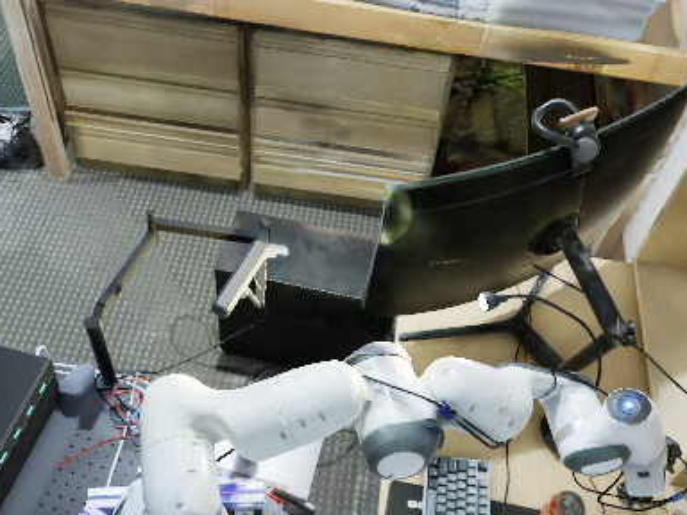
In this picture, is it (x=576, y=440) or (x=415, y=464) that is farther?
(x=576, y=440)

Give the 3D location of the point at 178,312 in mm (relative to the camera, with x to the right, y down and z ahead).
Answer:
(-569, 188, 2724)

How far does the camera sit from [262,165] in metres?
2.910

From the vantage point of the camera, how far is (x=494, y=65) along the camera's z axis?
3121mm

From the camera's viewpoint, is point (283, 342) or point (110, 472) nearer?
point (110, 472)

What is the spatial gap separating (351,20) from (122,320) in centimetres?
124.5

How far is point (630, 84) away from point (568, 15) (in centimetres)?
81.1

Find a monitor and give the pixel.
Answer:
[508, 231]

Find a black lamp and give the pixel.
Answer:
[492,301]

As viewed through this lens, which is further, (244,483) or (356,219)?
(356,219)

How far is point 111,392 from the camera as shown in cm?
169.2

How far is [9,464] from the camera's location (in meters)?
1.506

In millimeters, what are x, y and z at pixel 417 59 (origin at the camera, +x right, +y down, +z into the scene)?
(239, -635, 2540)

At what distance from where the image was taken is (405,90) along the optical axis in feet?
8.595

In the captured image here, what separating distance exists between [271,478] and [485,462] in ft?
1.427

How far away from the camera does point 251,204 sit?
3.059 metres

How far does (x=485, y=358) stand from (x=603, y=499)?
384 millimetres

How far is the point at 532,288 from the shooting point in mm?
1909

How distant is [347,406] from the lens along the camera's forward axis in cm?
111.6
